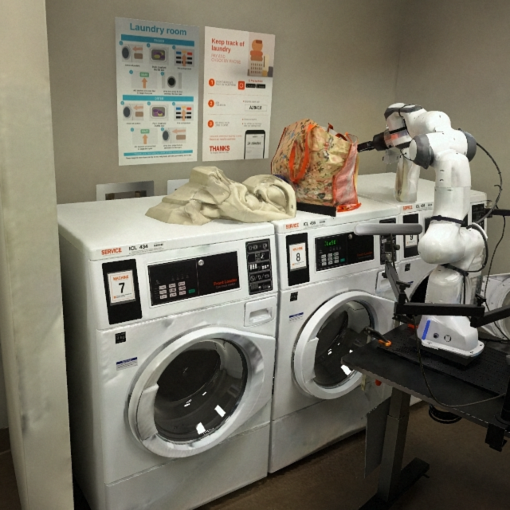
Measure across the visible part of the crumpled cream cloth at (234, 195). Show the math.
True size ~ 49.0 cm
Endpoints: (167, 195), (295, 195)
Size in pixels = 295 - 167 = 128 px
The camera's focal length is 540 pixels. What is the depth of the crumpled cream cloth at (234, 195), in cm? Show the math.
Depth = focal length * true size / size in pixels = 540 * 49.0 / 128 = 206.7 cm
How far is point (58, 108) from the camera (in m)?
2.158
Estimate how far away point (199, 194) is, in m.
1.962
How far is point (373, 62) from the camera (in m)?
3.150
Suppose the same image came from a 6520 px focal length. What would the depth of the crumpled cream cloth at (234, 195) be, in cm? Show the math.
Depth = focal length * true size / size in pixels = 6520 * 49.0 / 128 = 2495.9 cm
